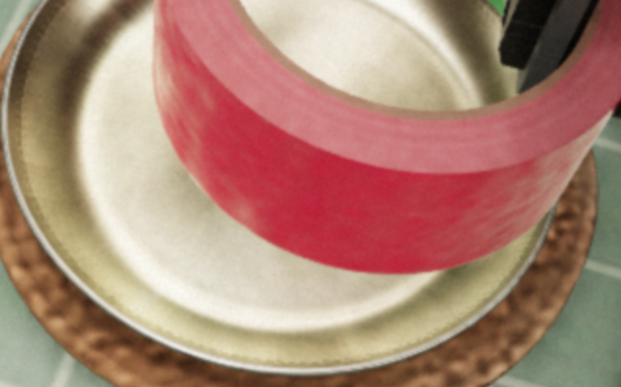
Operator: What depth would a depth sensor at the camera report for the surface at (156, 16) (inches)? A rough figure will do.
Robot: 10
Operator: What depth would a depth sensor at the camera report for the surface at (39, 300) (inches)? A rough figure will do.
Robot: 11
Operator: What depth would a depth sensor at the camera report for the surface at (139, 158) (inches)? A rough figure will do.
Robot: 12
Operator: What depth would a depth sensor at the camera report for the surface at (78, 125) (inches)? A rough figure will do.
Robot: 12
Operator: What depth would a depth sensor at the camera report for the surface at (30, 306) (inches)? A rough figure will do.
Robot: 11
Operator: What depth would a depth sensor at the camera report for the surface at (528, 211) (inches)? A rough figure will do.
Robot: 10
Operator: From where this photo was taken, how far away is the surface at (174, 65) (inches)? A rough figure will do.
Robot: 9
